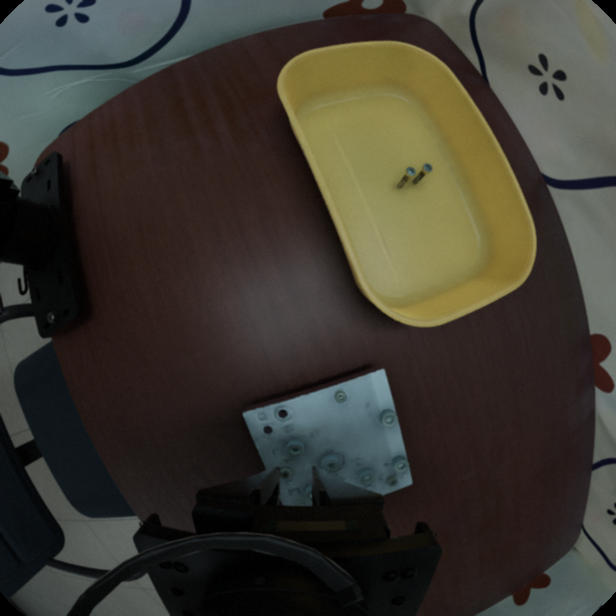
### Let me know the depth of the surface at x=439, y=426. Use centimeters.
23.9cm

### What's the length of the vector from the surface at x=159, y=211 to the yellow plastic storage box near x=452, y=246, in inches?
10.7in

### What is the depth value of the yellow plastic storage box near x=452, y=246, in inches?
9.3in

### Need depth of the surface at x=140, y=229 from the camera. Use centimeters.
23.3cm

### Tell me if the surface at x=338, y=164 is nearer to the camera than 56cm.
yes

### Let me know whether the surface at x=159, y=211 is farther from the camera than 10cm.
yes

